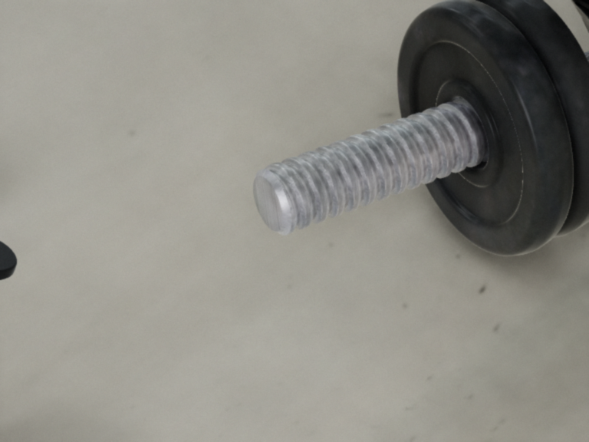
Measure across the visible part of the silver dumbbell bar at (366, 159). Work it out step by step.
Real span ≈ 2.4 cm
Edges: (357, 134), (382, 200)
Apparent span = √((382 - 357)² + (200 - 134)²) = 71 px
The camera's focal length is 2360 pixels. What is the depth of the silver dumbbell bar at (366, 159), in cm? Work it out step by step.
Distance from the camera = focal length × real span / apparent span = 2360 × 2.4 / 71 = 79.8 cm
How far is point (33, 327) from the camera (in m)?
0.84
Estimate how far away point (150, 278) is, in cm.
85.5
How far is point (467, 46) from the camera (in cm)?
80.7
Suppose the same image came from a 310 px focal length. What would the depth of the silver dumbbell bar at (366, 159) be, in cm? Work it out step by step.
Distance from the camera = focal length × real span / apparent span = 310 × 2.4 / 71 = 10.5 cm
